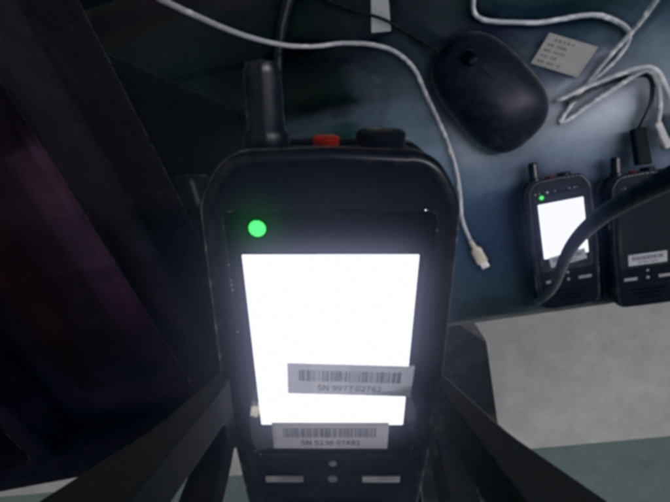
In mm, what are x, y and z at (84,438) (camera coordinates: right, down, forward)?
(-144, 109, 218)

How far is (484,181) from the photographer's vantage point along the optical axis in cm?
37.4

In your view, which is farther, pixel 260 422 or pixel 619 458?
pixel 619 458

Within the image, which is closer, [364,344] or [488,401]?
[364,344]

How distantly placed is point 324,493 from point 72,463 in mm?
181

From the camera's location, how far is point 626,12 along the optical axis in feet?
1.091

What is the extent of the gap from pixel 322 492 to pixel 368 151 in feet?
0.341

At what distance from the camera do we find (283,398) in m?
0.100

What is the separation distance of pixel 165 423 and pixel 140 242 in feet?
0.314

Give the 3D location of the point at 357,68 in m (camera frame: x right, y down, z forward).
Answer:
(0.022, -0.178, 0.368)

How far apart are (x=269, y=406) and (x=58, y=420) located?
0.642 feet

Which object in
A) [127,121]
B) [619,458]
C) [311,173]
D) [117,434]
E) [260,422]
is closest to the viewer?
[311,173]

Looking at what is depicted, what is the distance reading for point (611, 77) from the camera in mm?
330

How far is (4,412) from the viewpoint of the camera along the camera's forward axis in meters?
0.199

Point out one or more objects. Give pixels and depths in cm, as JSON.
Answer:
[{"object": "white cable", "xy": [388, 48], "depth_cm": 35.7}, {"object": "black mouse", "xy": [498, 111], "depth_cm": 32.6}]

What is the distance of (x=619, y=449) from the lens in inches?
50.41

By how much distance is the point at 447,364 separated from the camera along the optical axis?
1027 mm

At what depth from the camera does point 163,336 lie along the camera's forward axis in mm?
172
